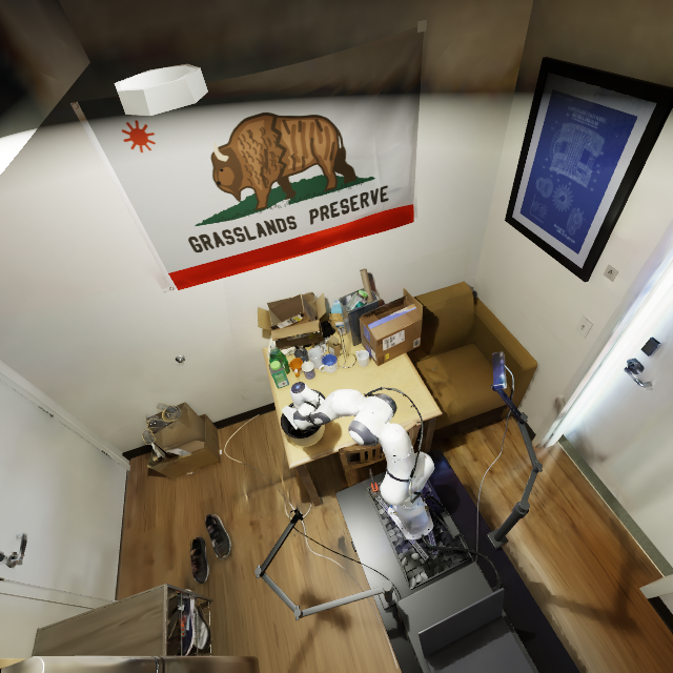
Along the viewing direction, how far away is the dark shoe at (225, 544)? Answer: 2.42 m
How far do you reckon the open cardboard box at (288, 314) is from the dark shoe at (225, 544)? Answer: 1.59 m
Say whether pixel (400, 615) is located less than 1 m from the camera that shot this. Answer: No
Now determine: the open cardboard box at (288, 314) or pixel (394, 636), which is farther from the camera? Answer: The open cardboard box at (288, 314)
